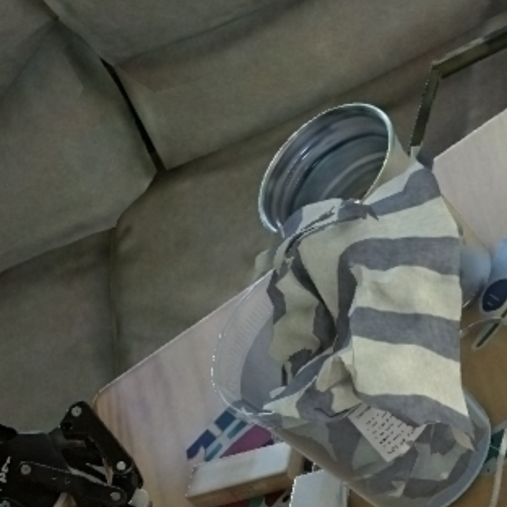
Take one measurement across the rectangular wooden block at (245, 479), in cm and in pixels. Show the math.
Real size: about 2.8 cm
Opposite edges: (239, 453), (250, 496)
Apparent size = sqrt((250 - 239)^2 + (496 - 453)^2) = 44 px
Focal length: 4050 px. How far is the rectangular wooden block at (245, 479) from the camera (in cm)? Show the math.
Distance from the camera = focal length * real size / apparent size = 4050 * 2.8 / 44 = 257.7 cm
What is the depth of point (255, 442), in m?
2.450
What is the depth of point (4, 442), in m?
2.393
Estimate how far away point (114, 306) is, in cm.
370.1
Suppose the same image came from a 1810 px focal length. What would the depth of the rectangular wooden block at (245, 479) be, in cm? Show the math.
Distance from the camera = focal length * real size / apparent size = 1810 * 2.8 / 44 = 115.2 cm
